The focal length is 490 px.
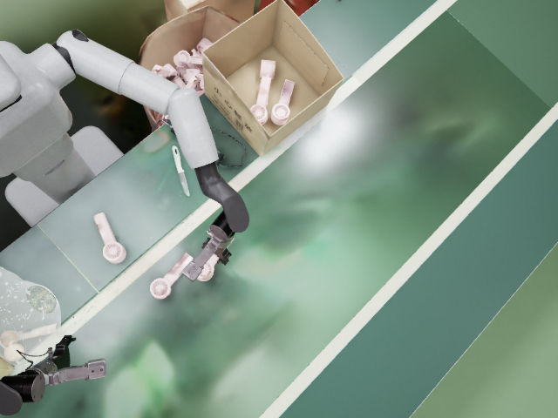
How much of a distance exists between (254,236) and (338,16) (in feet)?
2.987

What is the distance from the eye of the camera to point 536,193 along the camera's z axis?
1793 millimetres

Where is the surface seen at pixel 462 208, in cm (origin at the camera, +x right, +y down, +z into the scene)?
(65.0, -0.2, 174.1)

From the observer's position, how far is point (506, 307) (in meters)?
2.451

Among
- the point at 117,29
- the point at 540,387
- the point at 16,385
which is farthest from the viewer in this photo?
the point at 117,29

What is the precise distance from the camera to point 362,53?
1843 mm

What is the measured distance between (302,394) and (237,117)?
2.956 ft

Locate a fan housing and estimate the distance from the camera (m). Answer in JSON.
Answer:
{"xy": [282, 111], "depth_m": 1.695}

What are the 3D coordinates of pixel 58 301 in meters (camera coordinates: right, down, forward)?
(-0.672, 0.283, 1.500)

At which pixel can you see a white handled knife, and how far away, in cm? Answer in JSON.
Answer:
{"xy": [180, 167], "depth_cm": 164.3}

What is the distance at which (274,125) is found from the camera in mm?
1720

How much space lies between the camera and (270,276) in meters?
1.602

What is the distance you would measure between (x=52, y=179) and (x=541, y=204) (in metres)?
1.665

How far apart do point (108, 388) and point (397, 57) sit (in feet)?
4.973

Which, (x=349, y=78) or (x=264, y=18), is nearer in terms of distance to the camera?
(x=264, y=18)

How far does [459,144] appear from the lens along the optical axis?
1806 millimetres

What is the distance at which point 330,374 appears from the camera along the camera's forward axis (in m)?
1.549

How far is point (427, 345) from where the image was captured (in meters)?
1.610

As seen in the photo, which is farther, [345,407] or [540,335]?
[540,335]
